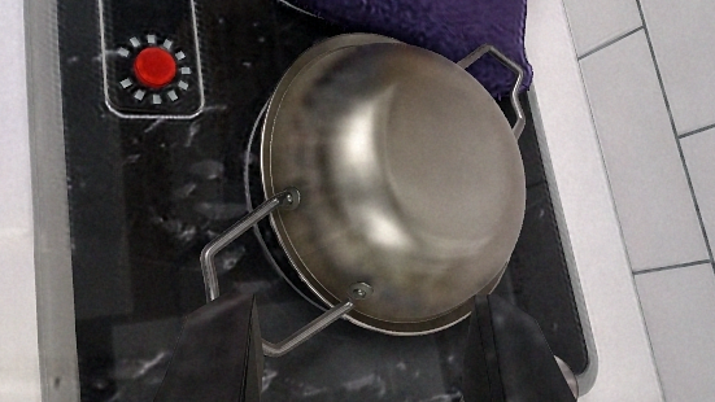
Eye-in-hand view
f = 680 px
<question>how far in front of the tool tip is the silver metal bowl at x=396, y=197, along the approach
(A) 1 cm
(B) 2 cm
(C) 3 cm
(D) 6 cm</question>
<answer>(D)</answer>
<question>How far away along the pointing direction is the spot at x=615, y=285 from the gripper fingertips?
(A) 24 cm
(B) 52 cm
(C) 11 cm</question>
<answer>(C)</answer>
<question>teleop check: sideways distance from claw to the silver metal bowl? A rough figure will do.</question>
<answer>right: 1 cm</answer>
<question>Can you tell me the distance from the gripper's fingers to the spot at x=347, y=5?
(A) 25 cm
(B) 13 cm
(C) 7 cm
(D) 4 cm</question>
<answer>(B)</answer>
